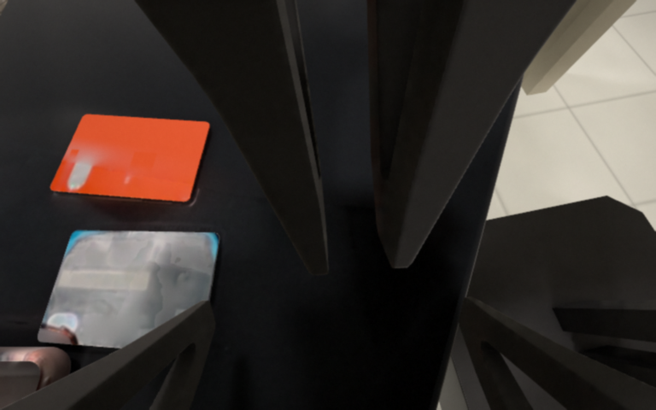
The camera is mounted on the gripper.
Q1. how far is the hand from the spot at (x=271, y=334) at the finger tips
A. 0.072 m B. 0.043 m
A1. B

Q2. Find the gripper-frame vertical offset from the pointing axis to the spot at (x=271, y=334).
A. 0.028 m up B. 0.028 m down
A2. B

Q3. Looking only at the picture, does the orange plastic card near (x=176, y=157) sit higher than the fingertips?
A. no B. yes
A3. B

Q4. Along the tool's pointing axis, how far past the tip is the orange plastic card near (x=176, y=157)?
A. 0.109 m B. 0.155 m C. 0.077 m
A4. C

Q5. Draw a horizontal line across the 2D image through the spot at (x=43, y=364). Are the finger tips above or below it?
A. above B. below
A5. A

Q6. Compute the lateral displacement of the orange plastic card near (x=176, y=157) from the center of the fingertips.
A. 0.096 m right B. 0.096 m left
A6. B

